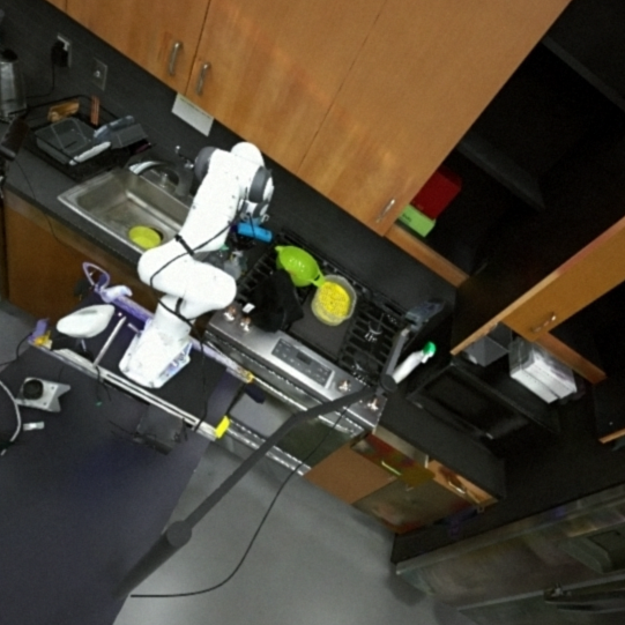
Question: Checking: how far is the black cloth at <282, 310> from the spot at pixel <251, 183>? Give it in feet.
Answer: 1.7 ft

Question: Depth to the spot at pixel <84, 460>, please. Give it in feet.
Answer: 3.5 ft

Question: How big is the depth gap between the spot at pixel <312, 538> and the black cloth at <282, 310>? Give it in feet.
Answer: 1.9 ft

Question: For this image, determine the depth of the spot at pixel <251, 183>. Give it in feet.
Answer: 3.7 ft

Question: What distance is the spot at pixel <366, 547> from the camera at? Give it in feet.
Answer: 7.2 ft

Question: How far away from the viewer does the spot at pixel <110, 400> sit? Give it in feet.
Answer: 3.9 ft

